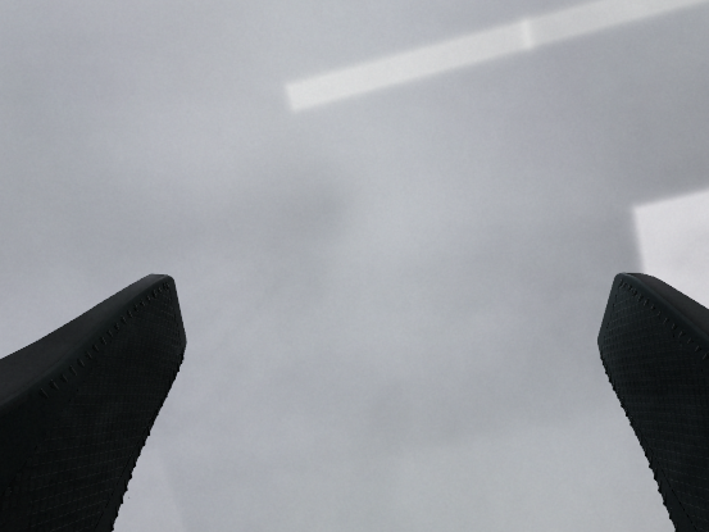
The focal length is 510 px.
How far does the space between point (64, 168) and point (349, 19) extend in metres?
0.144

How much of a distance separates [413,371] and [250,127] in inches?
5.27

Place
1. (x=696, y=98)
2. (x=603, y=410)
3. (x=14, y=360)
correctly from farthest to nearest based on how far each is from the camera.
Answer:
(x=603, y=410) > (x=696, y=98) > (x=14, y=360)

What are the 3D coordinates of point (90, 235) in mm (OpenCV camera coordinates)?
(-123, -14, 241)

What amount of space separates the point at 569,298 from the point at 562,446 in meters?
0.073

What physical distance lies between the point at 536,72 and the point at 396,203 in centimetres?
8.0

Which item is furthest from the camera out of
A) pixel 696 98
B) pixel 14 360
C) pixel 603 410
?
pixel 603 410

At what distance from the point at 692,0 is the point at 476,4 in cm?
8.7

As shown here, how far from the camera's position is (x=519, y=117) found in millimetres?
217

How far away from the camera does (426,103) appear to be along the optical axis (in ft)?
0.717

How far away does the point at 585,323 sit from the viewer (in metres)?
0.232

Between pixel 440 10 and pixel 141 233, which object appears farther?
pixel 141 233

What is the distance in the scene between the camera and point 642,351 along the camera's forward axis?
0.103 m

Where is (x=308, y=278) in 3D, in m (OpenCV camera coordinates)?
(-0.021, 0.006, 0.238)

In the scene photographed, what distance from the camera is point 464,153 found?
0.222m

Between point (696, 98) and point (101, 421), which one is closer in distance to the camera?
point (101, 421)

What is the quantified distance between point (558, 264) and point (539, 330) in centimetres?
3.1

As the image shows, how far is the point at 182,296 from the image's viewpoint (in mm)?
244

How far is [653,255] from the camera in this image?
224mm

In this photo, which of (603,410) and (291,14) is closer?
(291,14)

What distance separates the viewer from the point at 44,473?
77 millimetres

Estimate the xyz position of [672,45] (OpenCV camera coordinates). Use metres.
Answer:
(0.131, -0.091, 0.207)

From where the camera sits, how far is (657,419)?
98 mm
